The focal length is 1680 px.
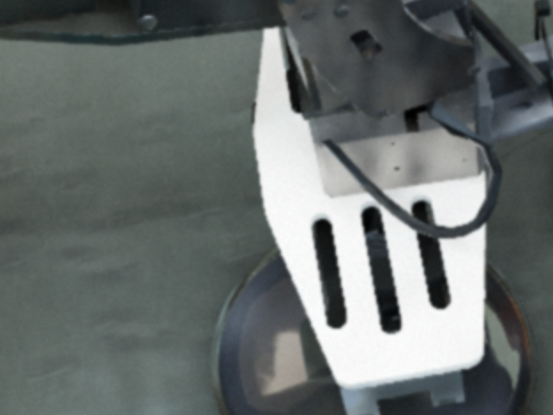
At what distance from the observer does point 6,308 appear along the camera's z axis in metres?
0.65

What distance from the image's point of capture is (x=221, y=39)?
71.3cm

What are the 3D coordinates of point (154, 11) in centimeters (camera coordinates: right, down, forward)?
(-2.8, -4.5, 39.3)

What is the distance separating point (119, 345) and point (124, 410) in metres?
0.03

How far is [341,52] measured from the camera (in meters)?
0.42

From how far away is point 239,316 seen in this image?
2.063 feet

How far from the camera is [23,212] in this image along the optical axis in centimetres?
67.1

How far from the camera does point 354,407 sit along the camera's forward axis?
479 millimetres

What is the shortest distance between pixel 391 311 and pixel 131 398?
0.533 ft

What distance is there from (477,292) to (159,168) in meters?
0.23

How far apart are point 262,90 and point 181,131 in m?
0.17

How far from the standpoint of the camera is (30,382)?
63.0 cm

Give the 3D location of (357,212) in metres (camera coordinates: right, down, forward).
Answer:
(0.024, 0.002, 0.493)

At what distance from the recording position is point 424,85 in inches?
17.22

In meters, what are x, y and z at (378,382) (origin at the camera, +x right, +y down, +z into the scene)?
(0.028, 0.049, 0.466)

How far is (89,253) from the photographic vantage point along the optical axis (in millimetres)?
659
